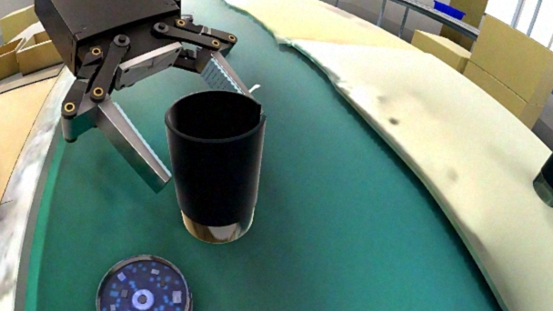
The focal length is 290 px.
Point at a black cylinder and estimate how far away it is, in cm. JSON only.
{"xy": [206, 196], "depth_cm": 17.7}
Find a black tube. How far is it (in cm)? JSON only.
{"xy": [547, 185], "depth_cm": 26.2}
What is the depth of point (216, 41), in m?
0.207
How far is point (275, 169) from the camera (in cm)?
28.9
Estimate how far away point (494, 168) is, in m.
0.307
